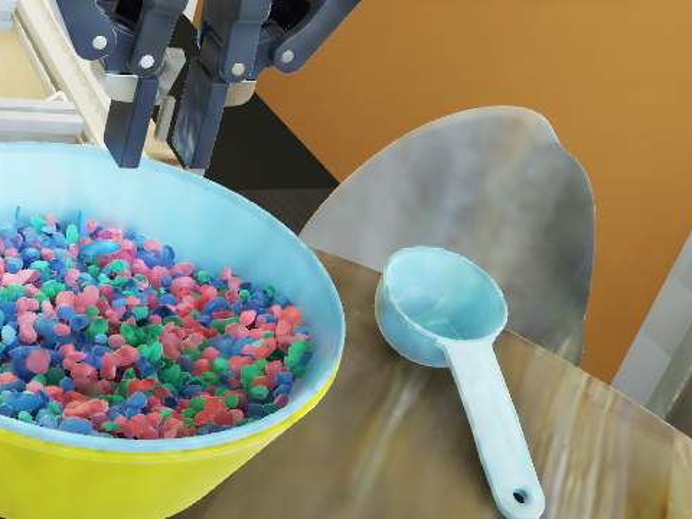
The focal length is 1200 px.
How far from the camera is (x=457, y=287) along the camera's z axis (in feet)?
1.89

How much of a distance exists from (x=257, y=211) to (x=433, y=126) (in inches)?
43.82

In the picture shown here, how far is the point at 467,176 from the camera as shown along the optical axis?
61.76 inches

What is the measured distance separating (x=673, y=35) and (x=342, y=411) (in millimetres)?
1821

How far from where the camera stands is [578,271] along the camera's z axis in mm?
1563

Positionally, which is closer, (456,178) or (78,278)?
(78,278)

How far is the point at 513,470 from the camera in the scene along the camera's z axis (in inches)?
19.31

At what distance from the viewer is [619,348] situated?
230.7 cm

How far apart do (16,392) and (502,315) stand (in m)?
0.24

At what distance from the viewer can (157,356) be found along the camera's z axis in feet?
1.39

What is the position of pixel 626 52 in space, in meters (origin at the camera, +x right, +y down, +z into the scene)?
(0.529, -0.390, 2.253)

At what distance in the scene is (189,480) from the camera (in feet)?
1.24

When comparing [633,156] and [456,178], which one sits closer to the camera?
[456,178]

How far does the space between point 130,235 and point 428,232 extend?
1.15 m

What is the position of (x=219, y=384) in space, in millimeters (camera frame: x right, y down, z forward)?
(-45, 44, 424)

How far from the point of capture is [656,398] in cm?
222.5

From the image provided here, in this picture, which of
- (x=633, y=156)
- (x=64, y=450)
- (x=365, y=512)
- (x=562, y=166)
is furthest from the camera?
(x=633, y=156)
